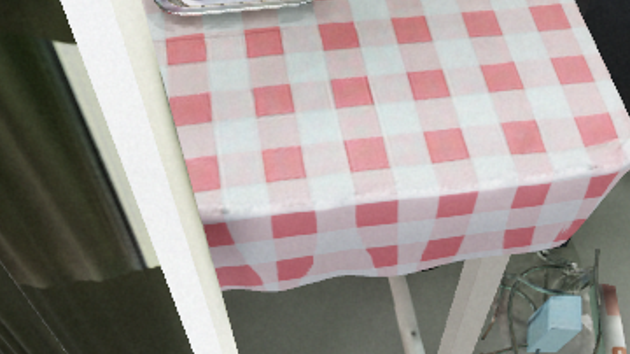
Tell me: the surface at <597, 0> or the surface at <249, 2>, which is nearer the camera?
Going with the surface at <249, 2>.
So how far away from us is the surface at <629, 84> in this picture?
About 112.5 centimeters from the camera.
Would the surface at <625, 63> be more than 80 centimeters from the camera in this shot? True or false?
True
